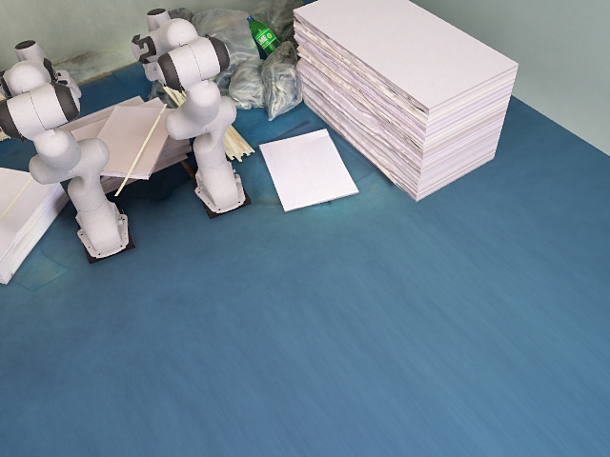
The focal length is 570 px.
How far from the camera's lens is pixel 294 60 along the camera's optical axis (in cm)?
248.4

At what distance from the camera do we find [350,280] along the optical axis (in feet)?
6.343

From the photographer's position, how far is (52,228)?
2.173 meters

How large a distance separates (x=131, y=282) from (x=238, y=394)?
23.37 inches

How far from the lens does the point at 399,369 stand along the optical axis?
5.601 feet

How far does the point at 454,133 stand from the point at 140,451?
1.444m

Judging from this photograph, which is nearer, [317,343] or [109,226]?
[317,343]

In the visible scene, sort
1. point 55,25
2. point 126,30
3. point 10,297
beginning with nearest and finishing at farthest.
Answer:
point 10,297
point 55,25
point 126,30

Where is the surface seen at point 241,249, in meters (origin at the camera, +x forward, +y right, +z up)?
(2.049, -0.230, -0.078)

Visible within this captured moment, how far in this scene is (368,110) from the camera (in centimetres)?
218.9

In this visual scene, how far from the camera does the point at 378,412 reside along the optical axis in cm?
162.4

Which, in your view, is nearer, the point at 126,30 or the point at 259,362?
the point at 259,362

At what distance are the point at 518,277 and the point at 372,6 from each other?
47.66 inches

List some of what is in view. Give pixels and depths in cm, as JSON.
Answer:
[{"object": "green plastic bottle", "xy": [271, 43], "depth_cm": 260.3}]

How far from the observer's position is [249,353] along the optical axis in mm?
1772

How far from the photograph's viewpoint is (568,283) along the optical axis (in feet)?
6.155

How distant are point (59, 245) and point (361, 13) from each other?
4.818 ft

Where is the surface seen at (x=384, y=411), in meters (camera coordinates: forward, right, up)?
(1.625, 0.229, -0.527)
